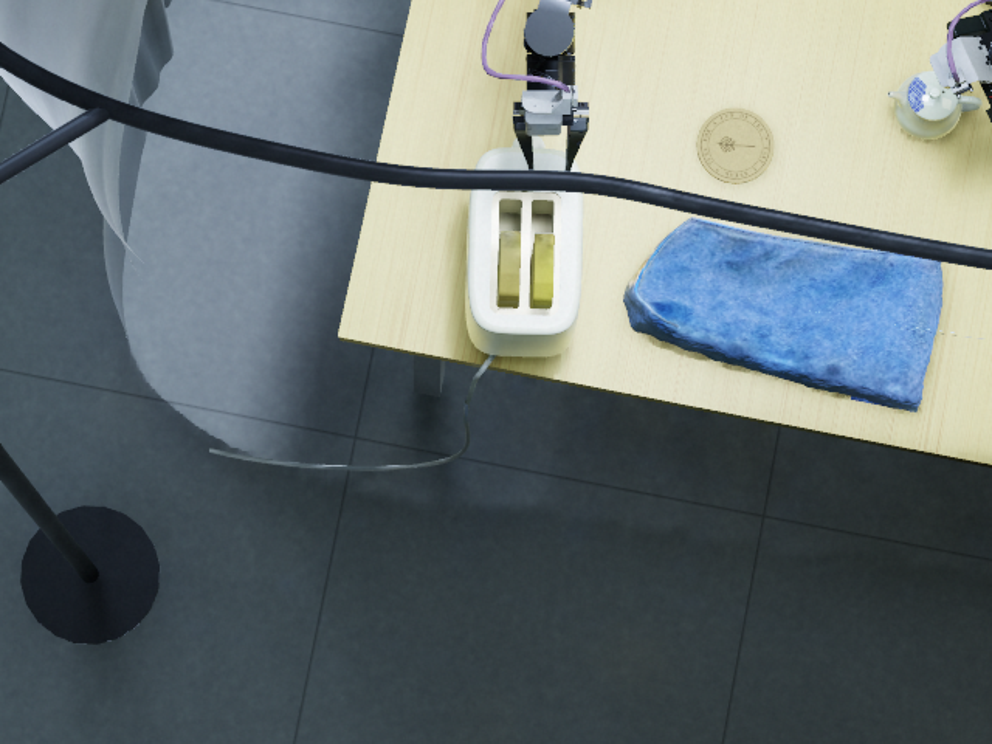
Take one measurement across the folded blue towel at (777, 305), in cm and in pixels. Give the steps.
Real span ≈ 37.9 cm
Edge pixels: (632, 276), (933, 338)
Span in pixels = √((933 − 632)² + (338 − 276)²) = 307 px
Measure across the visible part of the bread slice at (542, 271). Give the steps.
Real span ≈ 9.0 cm
Edge pixels: (541, 308), (544, 232)
Span in pixels = √((544 − 541)² + (308 − 232)²) = 76 px
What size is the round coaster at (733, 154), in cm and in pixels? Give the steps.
Real span ≈ 9.7 cm
Edge pixels: (696, 146), (773, 146)
Span in pixels = 773 − 696 = 77 px
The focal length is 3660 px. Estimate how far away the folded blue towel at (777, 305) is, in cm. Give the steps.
Depth = focal length × real span ÷ span in pixels = 3660 × 37.9 ÷ 307 = 451.8 cm
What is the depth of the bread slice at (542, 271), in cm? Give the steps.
Depth = focal length × real span ÷ span in pixels = 3660 × 9.0 ÷ 76 = 433.4 cm
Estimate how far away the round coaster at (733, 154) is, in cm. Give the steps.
Depth = focal length × real span ÷ span in pixels = 3660 × 9.7 ÷ 77 = 461.1 cm
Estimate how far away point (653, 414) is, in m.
5.29
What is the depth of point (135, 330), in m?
5.30
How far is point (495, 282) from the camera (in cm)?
439.6
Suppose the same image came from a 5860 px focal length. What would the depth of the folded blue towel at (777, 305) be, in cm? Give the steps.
Depth = focal length × real span ÷ span in pixels = 5860 × 37.9 ÷ 307 = 723.4 cm
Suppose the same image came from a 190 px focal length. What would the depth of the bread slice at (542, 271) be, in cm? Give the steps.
Depth = focal length × real span ÷ span in pixels = 190 × 9.0 ÷ 76 = 22.5 cm
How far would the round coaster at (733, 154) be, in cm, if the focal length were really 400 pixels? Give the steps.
Depth = focal length × real span ÷ span in pixels = 400 × 9.7 ÷ 77 = 50.4 cm
